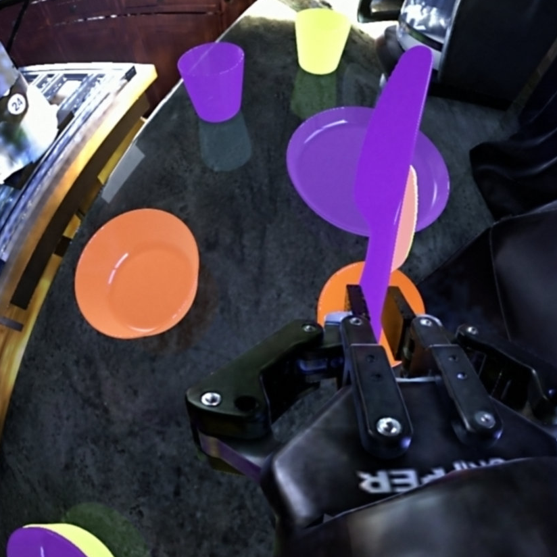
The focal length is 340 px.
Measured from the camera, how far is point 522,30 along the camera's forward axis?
0.894 ft

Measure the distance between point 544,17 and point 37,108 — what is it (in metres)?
0.785

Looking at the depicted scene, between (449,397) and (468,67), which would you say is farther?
(468,67)

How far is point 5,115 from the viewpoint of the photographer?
366 mm

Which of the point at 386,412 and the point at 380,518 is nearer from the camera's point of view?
the point at 380,518

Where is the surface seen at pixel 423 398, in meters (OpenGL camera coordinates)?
(0.041, -0.034, -0.085)

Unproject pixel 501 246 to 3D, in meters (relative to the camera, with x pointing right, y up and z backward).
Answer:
(0.214, 0.032, -0.274)

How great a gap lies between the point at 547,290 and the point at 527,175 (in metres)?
0.208

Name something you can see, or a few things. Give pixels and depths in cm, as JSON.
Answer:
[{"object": "yellow bowl", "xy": [94, 551], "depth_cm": 19.6}, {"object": "pale yellow cup", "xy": [314, 32], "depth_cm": 35.0}, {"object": "purple utensil", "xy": [376, 167], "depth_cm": 12.8}, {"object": "purple cup", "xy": [219, 88], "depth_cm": 33.0}, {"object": "orange bowl", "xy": [137, 276], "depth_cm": 31.5}]

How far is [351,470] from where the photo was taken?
64 millimetres

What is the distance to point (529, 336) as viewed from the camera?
0.228m

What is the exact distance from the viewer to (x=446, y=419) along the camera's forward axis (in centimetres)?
7.7

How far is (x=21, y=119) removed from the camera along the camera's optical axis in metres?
0.398

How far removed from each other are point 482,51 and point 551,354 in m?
0.399

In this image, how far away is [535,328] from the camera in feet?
0.730

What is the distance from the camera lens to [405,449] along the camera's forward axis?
0.217 feet

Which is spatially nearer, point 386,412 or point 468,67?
point 386,412

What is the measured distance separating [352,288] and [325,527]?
0.125 metres
